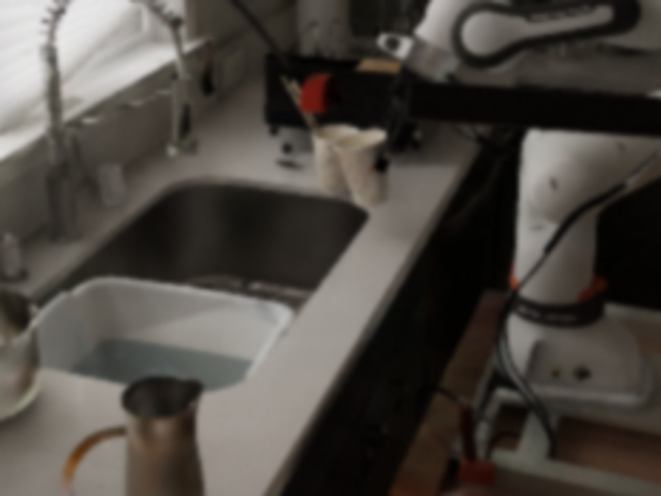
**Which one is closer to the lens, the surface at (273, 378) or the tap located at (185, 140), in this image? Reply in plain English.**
From the camera's viewpoint, the closer of the surface at (273, 378) and the tap located at (185, 140) is the surface at (273, 378).

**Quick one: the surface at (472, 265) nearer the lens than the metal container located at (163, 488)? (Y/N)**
N.

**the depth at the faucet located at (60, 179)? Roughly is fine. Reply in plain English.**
The z-distance from the camera to the faucet located at (60, 179) is 1.6 metres.

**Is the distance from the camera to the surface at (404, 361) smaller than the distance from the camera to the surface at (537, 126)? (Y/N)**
N.

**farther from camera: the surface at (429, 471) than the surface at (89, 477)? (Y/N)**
Y.

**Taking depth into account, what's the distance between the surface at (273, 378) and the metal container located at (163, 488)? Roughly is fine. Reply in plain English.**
Measured in 3D, the distance from the surface at (273, 378) to the metal container located at (163, 488) is 0.4 metres.

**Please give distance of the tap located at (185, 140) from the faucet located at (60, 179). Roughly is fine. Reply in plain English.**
The actual distance between the tap located at (185, 140) and the faucet located at (60, 179) is close to 0.2 metres.

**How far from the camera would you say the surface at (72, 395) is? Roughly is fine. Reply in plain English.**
The picture puts the surface at (72, 395) at a depth of 1.3 metres.

